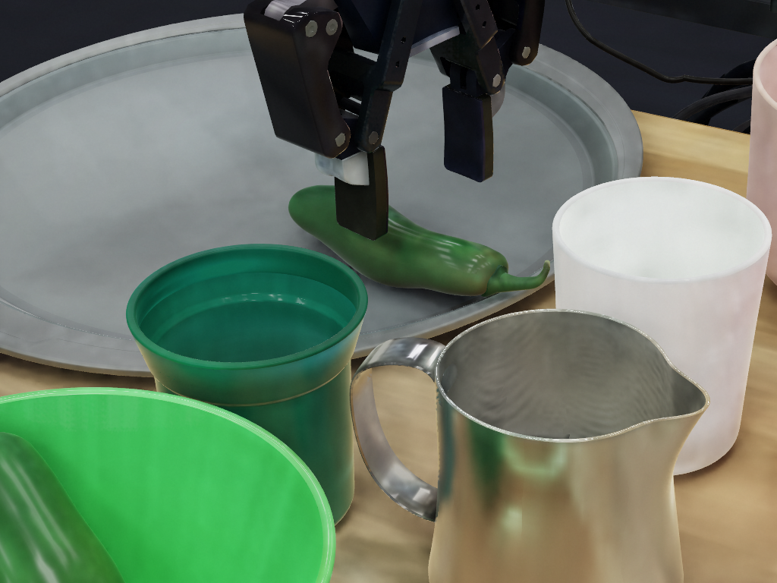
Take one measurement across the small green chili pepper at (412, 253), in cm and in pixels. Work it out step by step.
Real size ≈ 2.6 cm
Endpoints: (401, 287), (422, 227)
Size in the image = √((422 − 401)² + (287 − 227)²) = 64 px
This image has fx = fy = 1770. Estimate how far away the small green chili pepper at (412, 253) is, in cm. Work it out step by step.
Distance = focal length × real size / size in the image = 1770 × 2.6 / 64 = 71.9 cm
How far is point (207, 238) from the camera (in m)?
0.758
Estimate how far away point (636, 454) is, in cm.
49.7
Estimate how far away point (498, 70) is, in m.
0.695
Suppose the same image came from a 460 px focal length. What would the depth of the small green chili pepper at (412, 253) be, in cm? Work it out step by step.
Distance = focal length × real size / size in the image = 460 × 2.6 / 64 = 18.7 cm
